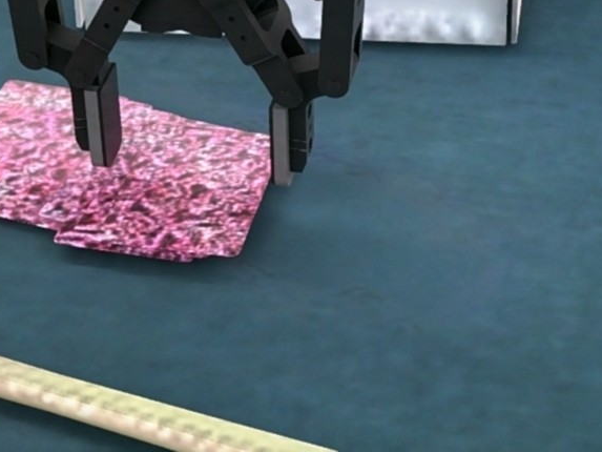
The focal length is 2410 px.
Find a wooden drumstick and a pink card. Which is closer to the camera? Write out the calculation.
Wooden drumstick: pixel (78, 399), depth ≈ 84.6 cm
Pink card: pixel (183, 187), depth ≈ 95.9 cm
Comparison: 84.6 < 95.9
Answer: wooden drumstick
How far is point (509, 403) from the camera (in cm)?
86.2
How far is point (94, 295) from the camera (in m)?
0.920
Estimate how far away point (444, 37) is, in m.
1.067
